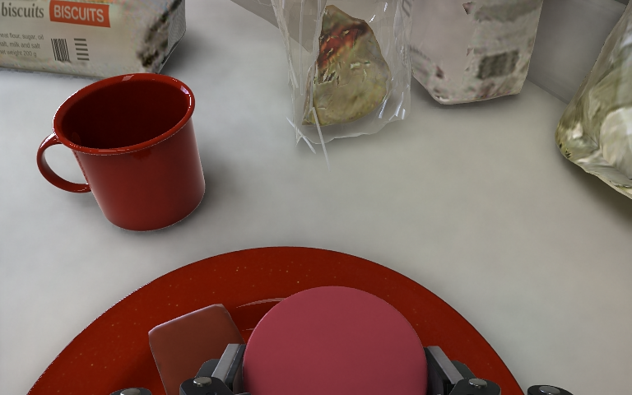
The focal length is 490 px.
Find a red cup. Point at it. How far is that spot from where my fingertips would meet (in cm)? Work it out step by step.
Where the fingertips would meet: pixel (333, 367), depth ≈ 19.5 cm
Red cup: pixel (137, 129), depth ≈ 38.4 cm
Forward = object depth − fingertip depth = 38.4 − 19.5 = 18.9 cm
Right of the fingertips ≈ -14.5 cm
Down from the fingertips ≈ -12.0 cm
Straight-line distance = √(forward² + right² + down²) = √(18.9² + (-14.5)² + (-12.0)²) = 26.7 cm
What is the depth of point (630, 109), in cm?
33.7
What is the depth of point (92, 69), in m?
0.499
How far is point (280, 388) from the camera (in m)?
0.166
